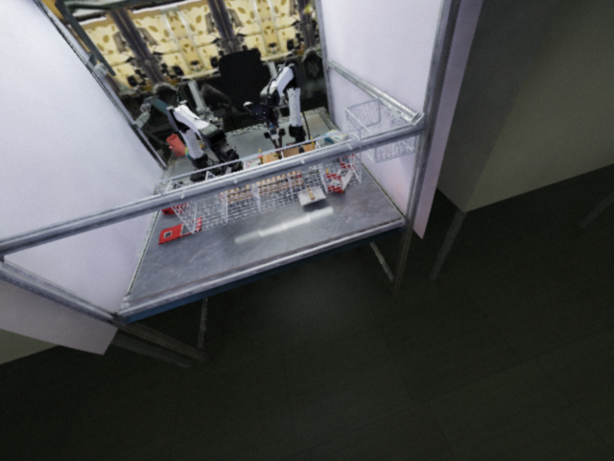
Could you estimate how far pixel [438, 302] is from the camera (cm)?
136.2 centimetres
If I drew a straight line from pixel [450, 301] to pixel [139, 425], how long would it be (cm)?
186.8 centimetres
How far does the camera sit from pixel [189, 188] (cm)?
59.2 centimetres
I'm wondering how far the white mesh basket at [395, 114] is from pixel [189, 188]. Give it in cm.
68.4 centimetres
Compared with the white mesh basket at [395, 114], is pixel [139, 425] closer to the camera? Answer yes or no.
no
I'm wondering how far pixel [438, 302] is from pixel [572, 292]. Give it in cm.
76.4 centimetres
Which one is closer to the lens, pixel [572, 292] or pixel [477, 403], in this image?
pixel [477, 403]
